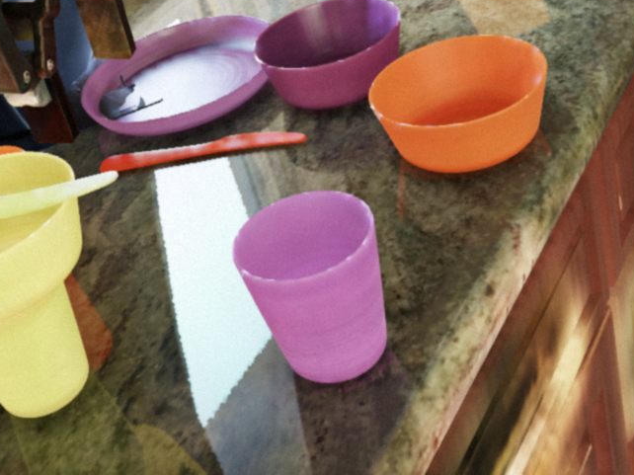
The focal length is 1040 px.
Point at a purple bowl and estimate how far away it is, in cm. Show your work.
Position in the image: (302, 47)
Edges: (264, 71), (398, 37)
Apparent size = √((398 - 264)² + (71 - 37)²) = 138 px
Physical size ≈ 10.6 cm
Distance = focal length × physical size / apparent size = 1040 × 10.6 / 138 = 79.9 cm
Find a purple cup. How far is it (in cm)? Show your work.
Position in the image: (289, 247)
Edges: (283, 198), (368, 369)
Apparent size = √((368 - 283)² + (369 - 198)²) = 191 px
Physical size ≈ 10.3 cm
Distance = focal length × physical size / apparent size = 1040 × 10.3 / 191 = 56.1 cm
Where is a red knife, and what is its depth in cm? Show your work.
Position in the image: (192, 151)
Edges: (100, 165), (301, 133)
Apparent size = √((301 - 100)² + (165 - 133)²) = 204 px
Physical size ≈ 16.7 cm
Distance = focal length × physical size / apparent size = 1040 × 16.7 / 204 = 85.1 cm
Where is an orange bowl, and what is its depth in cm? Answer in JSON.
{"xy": [477, 108], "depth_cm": 74.7}
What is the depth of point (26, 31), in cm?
44.8
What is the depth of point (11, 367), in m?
0.584
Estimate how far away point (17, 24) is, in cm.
44.5
